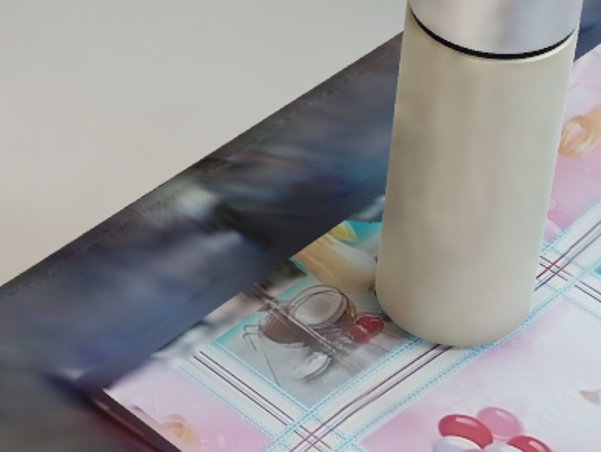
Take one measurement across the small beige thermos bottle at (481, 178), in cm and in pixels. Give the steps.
Actual size ≈ 6.4 cm
Endpoints: (388, 166), (551, 188)
Size in pixels = sqrt((551 - 388)^2 + (188 - 166)^2) = 164 px
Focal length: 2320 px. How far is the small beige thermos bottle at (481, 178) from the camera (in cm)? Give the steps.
Depth = focal length * actual size / size in pixels = 2320 * 6.4 / 164 = 90.5 cm
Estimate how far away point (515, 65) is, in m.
0.850
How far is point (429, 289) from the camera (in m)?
0.925
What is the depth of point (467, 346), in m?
0.944
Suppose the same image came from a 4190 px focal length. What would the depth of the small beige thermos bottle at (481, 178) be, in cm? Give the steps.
Depth = focal length * actual size / size in pixels = 4190 * 6.4 / 164 = 163.5 cm
